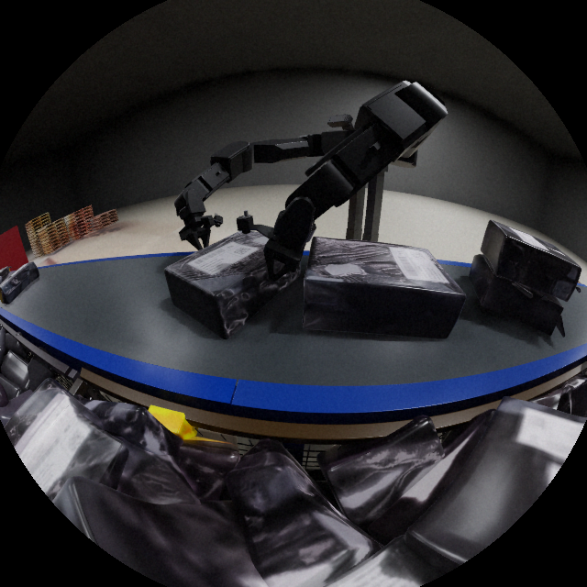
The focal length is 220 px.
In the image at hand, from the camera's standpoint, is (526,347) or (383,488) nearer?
(383,488)

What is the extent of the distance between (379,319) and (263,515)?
0.363 metres

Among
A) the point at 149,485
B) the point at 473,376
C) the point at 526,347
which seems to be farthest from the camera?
the point at 526,347

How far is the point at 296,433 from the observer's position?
11.28 inches

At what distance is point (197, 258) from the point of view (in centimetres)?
48.3

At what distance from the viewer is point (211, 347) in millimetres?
394

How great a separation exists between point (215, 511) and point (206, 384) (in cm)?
20.4

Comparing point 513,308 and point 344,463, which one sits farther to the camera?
point 513,308

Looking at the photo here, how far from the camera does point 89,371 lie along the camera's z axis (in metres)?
0.333

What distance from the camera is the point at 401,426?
0.905 feet

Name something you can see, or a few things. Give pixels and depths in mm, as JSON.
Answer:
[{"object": "boxy black grey parcel", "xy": [359, 295], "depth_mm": 365}]

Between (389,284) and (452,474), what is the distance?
1.078 feet

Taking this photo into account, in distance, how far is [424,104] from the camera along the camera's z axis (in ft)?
0.766

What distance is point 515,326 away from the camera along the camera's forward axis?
0.393 m

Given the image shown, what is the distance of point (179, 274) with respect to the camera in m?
0.423

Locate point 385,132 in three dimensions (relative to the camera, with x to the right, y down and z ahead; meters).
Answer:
(0.150, -0.262, 0.269)

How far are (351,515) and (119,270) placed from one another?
1.053 meters

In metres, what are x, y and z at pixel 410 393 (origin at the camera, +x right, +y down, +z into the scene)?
(0.189, 0.161, 0.296)
